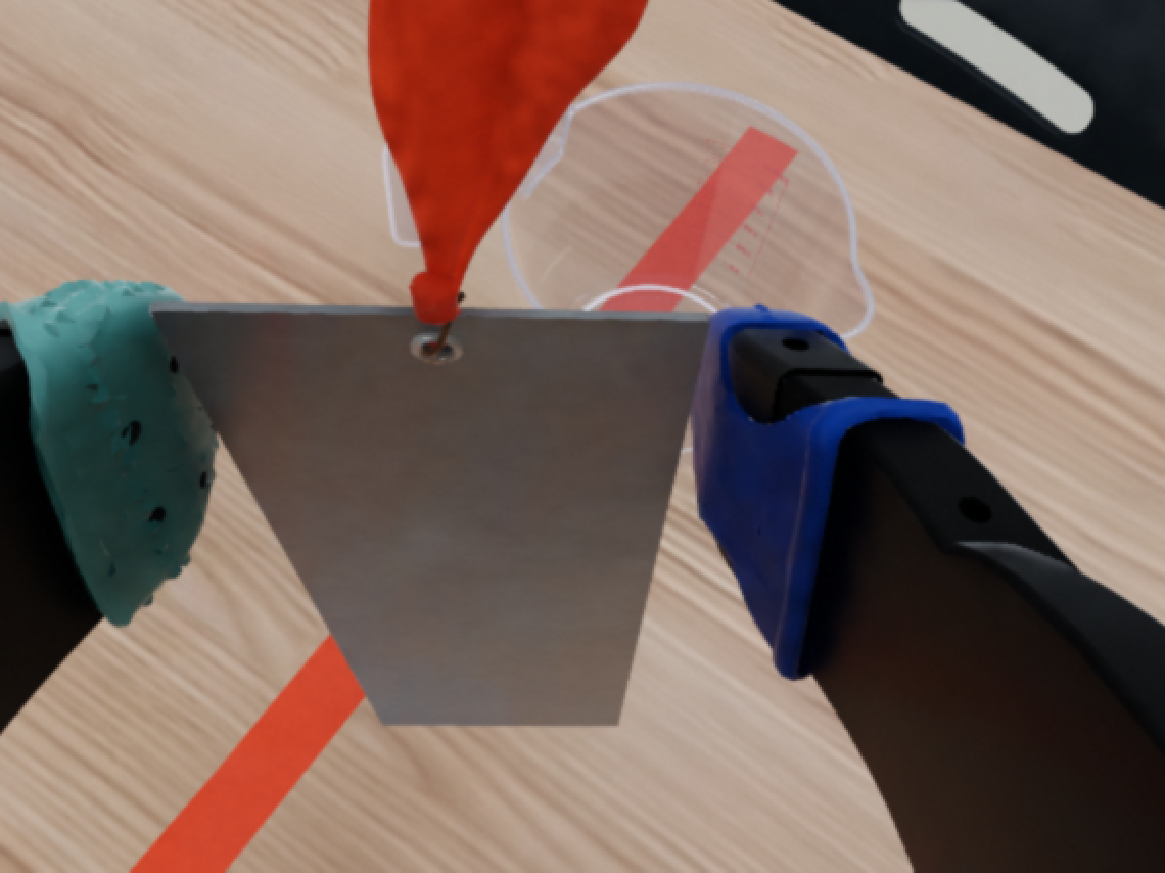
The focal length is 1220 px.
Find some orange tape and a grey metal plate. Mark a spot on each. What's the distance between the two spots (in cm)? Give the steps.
Orange tape: pixel (309, 722), depth ≈ 33.7 cm
Grey metal plate: pixel (530, 518), depth ≈ 13.1 cm
Gap in the image plane ≈ 11.0 cm
Depth gap = 33.7 - 13.1 = 20.6 cm
Straight-line distance = sqrt(gap in the image plane^2 + depth gap^2) = sqrt(11.0^2 + 20.6^2) = 23.4 cm
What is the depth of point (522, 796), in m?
0.332
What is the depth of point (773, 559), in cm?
10.9
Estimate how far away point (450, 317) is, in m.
0.093
